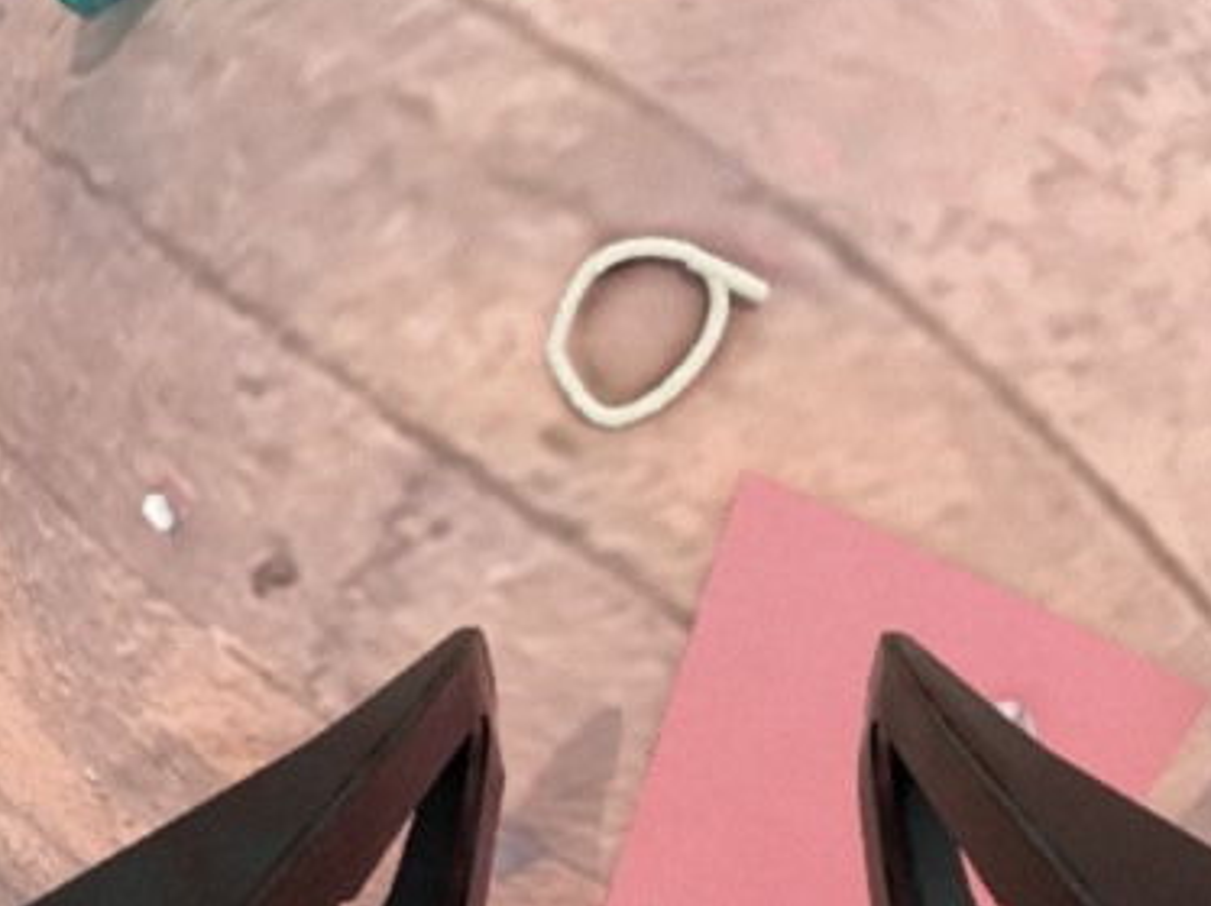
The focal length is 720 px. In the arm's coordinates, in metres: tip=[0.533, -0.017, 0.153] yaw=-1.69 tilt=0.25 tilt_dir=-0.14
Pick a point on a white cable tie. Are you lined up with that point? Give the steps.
White cable tie: at (726, 279)
Going straight down, the gripper lands at: (678, 485)
Offset right in the image ≈ 0.011 m
Offset up in the image ≈ 0.053 m
Image right, in the arm's axes = (cos(yaw), sin(yaw)) = (cos(-1.69), sin(-1.69)) = (-0.119, -0.993)
Image up, in the arm's axes = (-sin(yaw), cos(yaw)) = (0.993, -0.119)
Move = offset right × image right + offset up × image up = 0.011 × (-0.119, -0.993) + 0.053 × (0.993, -0.119) = (0.051, -0.017) m
Target = tip + move = (0.533, -0.017) + (0.051, -0.017) = (0.584, -0.034) m
Distance to move = √(0.051² + (-0.017)²) = 0.054 m
Lined up (within 0.02 m)? 0.054 ≥ 0.02, so no
